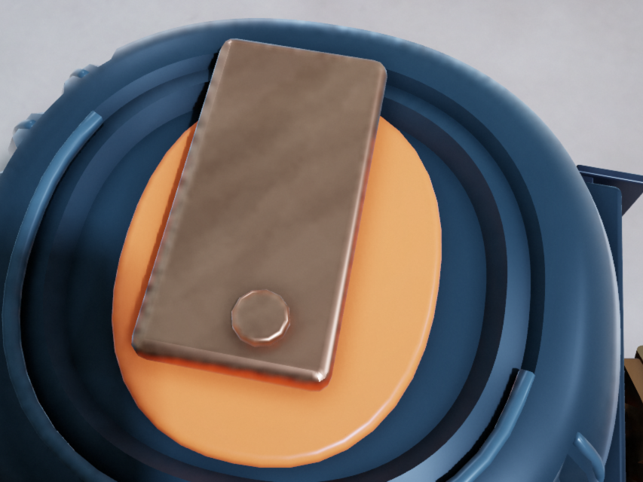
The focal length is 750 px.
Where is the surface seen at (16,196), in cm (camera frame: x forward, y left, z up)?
(7.3, 3.0, 0.4)

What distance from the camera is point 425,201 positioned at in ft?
0.25

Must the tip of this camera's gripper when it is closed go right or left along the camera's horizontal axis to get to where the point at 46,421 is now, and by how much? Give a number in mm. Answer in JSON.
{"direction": "left", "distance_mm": 20}

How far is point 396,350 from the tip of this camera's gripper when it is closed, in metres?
0.02

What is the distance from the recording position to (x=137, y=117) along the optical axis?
78 mm

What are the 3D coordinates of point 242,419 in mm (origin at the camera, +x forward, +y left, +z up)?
(66, 7, -16)

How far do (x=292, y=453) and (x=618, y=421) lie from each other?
0.108 feet

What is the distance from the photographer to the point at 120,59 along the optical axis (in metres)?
0.08

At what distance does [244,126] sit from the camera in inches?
2.93

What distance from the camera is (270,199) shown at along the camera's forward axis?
0.233 ft

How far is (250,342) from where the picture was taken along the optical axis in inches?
2.52

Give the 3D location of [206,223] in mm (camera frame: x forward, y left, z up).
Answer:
(70, 11, 2)

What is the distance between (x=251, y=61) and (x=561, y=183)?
0.112 ft

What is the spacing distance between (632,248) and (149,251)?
115 millimetres

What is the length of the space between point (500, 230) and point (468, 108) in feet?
0.05

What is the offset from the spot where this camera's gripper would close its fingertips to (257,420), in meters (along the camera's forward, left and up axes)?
(-0.019, 0.002, 0.002)

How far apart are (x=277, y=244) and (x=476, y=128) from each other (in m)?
0.03

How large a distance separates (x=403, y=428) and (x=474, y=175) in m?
0.03

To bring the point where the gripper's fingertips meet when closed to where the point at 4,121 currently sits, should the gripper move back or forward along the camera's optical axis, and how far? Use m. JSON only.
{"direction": "forward", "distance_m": 0.080}

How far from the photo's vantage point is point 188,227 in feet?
0.23

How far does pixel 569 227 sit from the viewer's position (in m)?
0.07

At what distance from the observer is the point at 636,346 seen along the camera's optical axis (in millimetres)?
145
